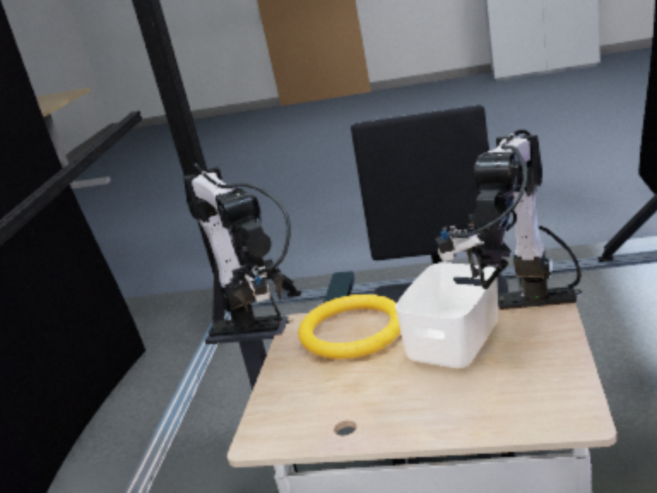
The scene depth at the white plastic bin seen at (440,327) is 1.60 m.
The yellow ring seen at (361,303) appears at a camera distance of 1.96 m.
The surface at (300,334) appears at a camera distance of 1.85 m.
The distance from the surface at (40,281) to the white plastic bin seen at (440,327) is 1.67 m.
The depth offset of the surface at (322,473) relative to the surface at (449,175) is -0.61 m.
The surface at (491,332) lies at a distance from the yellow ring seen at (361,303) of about 0.38 m.
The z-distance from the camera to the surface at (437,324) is 1.60 m.
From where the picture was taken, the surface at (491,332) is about 1.75 m away.
